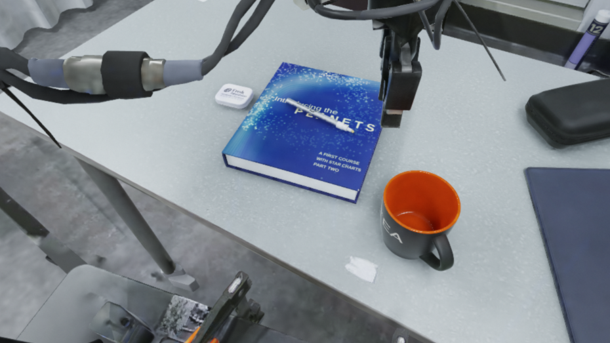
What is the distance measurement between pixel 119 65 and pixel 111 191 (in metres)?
0.773

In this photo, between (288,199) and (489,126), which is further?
(489,126)

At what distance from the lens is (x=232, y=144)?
0.566m

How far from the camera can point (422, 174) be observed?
461 millimetres

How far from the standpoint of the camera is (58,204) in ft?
4.837

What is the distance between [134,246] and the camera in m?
1.353

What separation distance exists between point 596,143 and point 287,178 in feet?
1.640

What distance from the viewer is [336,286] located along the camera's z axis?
1.511ft

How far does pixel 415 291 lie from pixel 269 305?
2.755 feet

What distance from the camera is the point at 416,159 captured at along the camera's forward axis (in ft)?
1.914

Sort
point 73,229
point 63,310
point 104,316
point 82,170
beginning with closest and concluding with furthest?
1. point 104,316
2. point 63,310
3. point 73,229
4. point 82,170

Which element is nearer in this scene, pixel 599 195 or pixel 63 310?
pixel 63 310

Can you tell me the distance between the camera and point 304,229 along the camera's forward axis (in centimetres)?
51.2

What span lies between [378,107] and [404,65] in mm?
266

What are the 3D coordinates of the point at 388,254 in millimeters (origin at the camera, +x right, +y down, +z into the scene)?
(109, 107, 485)

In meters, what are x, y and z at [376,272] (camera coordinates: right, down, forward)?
(0.090, 0.126, 0.470)

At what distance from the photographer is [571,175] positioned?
0.540 meters
